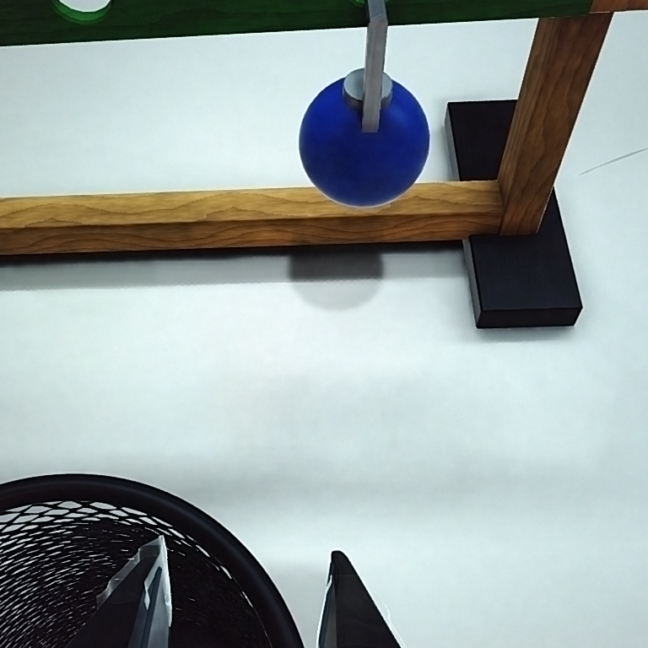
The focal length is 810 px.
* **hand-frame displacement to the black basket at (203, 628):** 18 millimeters to the left; 100 millimeters down; 84 millimeters forward
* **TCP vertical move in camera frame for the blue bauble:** up
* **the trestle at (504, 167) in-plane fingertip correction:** 79 millimeters to the right; 4 millimeters up
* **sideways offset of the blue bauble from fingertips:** 24 millimeters to the right
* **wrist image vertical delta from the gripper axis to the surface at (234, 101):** 8 millimeters up
